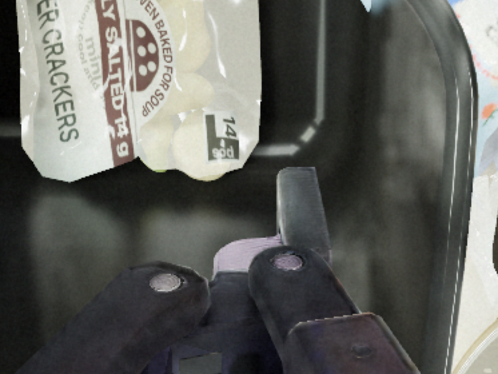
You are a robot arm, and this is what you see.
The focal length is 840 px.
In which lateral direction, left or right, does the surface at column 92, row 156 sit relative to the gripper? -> left
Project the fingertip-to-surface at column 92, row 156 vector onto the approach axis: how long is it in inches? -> 5.1 in
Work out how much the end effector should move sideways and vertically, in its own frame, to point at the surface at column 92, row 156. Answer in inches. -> 3.5 in to the left / 1.7 in down
